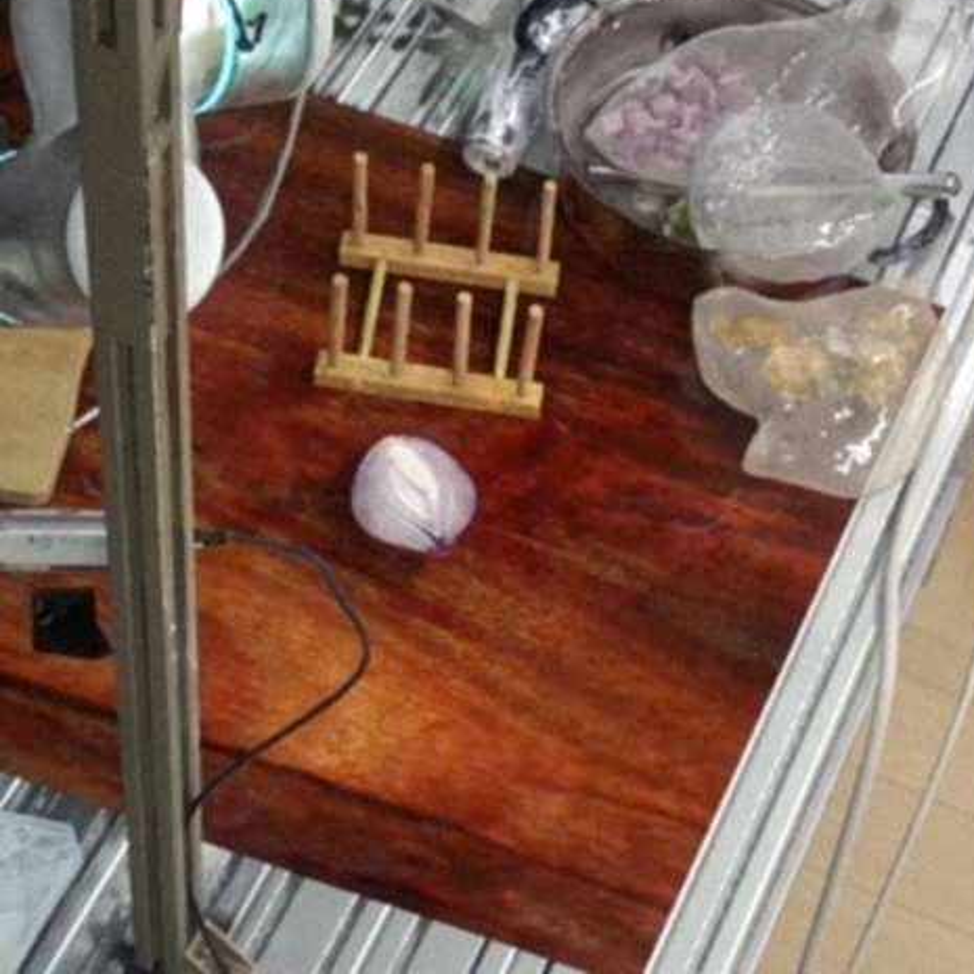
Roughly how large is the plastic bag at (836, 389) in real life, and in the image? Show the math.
Actual span ≈ 15.5 cm
Opposite edges: (718, 396), (939, 384)
Apparent span = √((939 - 718)² + (396 - 384)²) = 221 px
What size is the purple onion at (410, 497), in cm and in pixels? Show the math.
Actual span ≈ 8.2 cm
Opposite edges: (358, 471), (466, 525)
Apparent span = √((466 - 358)² + (525 - 471)²) = 121 px
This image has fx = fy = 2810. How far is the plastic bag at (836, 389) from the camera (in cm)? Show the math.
Distance = focal length × actual span / apparent span = 2810 × 15.5 / 221 = 197.1 cm
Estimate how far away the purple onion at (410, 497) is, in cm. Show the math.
Distance = focal length × actual span / apparent span = 2810 × 8.2 / 121 = 190.4 cm
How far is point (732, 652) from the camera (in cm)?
186.6
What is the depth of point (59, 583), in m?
1.817
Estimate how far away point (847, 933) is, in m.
2.590
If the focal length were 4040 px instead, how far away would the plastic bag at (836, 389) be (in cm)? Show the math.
Distance = focal length × actual span / apparent span = 4040 × 15.5 / 221 = 283.3 cm
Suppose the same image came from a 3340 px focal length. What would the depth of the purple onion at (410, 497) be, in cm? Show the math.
Distance = focal length × actual span / apparent span = 3340 × 8.2 / 121 = 226.3 cm
